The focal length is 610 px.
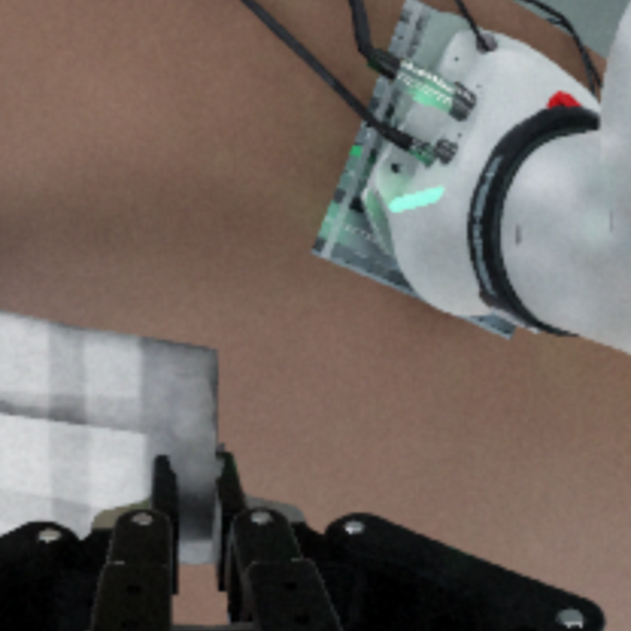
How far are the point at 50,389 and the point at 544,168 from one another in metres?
0.251

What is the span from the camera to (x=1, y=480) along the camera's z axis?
174 millimetres

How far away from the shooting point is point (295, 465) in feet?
1.634

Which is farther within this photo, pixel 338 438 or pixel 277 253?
pixel 338 438

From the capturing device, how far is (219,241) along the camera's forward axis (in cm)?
45.0

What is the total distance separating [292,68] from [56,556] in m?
0.412

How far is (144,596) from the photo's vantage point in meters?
0.084

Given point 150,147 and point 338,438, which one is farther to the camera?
point 338,438

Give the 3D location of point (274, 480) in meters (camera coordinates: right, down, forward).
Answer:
(-0.031, 0.138, 0.497)

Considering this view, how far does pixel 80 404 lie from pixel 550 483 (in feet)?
1.679

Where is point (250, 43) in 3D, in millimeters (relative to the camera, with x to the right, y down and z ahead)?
(-43, -205, 428)

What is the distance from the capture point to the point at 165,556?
0.335 ft

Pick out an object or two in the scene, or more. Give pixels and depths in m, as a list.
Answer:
- checkered cloth [16,441]: 0.171 m

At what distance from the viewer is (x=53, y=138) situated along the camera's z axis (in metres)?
0.409

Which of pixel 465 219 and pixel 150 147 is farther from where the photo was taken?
pixel 150 147

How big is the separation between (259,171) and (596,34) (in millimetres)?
1249

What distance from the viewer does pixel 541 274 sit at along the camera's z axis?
0.949 feet

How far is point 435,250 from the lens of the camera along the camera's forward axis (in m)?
0.404
